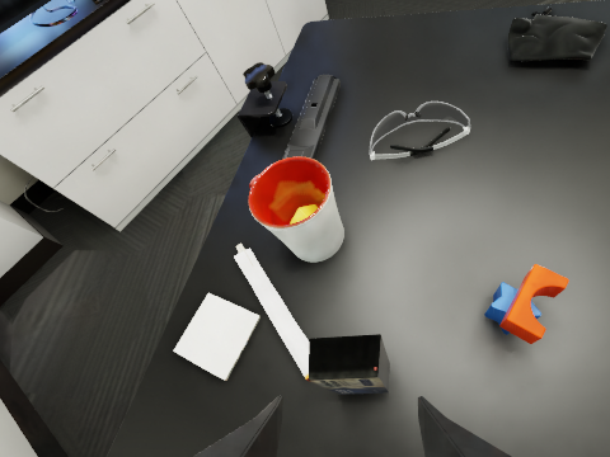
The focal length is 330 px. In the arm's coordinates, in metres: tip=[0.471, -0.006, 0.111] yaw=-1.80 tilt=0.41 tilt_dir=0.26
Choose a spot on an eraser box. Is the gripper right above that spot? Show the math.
Eraser box: pixel (360, 354)
Spot straight below the gripper: (382, 407)
Error right in the picture ≈ -0.001 m
Error up in the picture ≈ 0.033 m
Picture right, in the arm's axes = (cos(yaw), sin(yaw)) = (cos(-1.80), sin(-1.80)) = (-0.227, -0.974)
Picture up, in the arm's axes = (-sin(yaw), cos(yaw)) = (0.974, -0.227)
Move = error right * picture right + error up * picture up = -0.001 * (-0.227, -0.974) + 0.033 * (0.974, -0.227) = (0.032, -0.007) m
Goal = tip + move = (0.471, -0.006) + (0.032, -0.007) = (0.503, -0.013) m
Length of the move = sqrt(0.032^2 + (-0.007)^2) = 0.033 m
Lined up (within 0.02 m)? 0.033 >= 0.02, so no
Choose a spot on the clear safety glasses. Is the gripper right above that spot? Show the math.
Clear safety glasses: pixel (435, 107)
Spot straight below the gripper: (382, 407)
Error right in the picture ≈ 0.096 m
Error up in the picture ≈ 0.376 m
Picture right, in the arm's axes = (cos(yaw), sin(yaw)) = (cos(-1.80), sin(-1.80)) = (-0.227, -0.974)
Picture up, in the arm's axes = (-sin(yaw), cos(yaw)) = (0.974, -0.227)
Move = error right * picture right + error up * picture up = 0.096 * (-0.227, -0.974) + 0.376 * (0.974, -0.227) = (0.344, -0.179) m
Goal = tip + move = (0.471, -0.006) + (0.344, -0.179) = (0.815, -0.185) m
Length of the move = sqrt(0.344^2 + (-0.179)^2) = 0.388 m
Lined up (within 0.02 m)? 0.388 >= 0.02, so no
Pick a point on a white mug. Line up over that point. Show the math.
White mug: pixel (280, 206)
Spot straight below the gripper: (382, 407)
Error right in the picture ≈ -0.108 m
Error up in the picture ≈ 0.214 m
Picture right, in the arm's axes = (cos(yaw), sin(yaw)) = (cos(-1.80), sin(-1.80)) = (-0.227, -0.974)
Picture up, in the arm's axes = (-sin(yaw), cos(yaw)) = (0.974, -0.227)
Move = error right * picture right + error up * picture up = -0.108 * (-0.227, -0.974) + 0.214 * (0.974, -0.227) = (0.233, 0.057) m
Goal = tip + move = (0.471, -0.006) + (0.233, 0.057) = (0.704, 0.051) m
Length of the move = sqrt(0.233^2 + 0.057^2) = 0.240 m
Lined up before the move (within 0.02 m)? 0.240 >= 0.02, so no
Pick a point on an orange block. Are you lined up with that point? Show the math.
Orange block: pixel (533, 331)
Spot straight below the gripper: (382, 407)
Error right in the picture ≈ 0.133 m
Error up in the picture ≈ 0.055 m
Picture right, in the arm's axes = (cos(yaw), sin(yaw)) = (cos(-1.80), sin(-1.80)) = (-0.227, -0.974)
Picture up, in the arm's axes = (-sin(yaw), cos(yaw)) = (0.974, -0.227)
Move = error right * picture right + error up * picture up = 0.133 * (-0.227, -0.974) + 0.055 * (0.974, -0.227) = (0.023, -0.142) m
Goal = tip + move = (0.471, -0.006) + (0.023, -0.142) = (0.494, -0.148) m
Length of the move = sqrt(0.023^2 + (-0.142)^2) = 0.144 m
Lined up (within 0.02 m)? 0.144 >= 0.02, so no
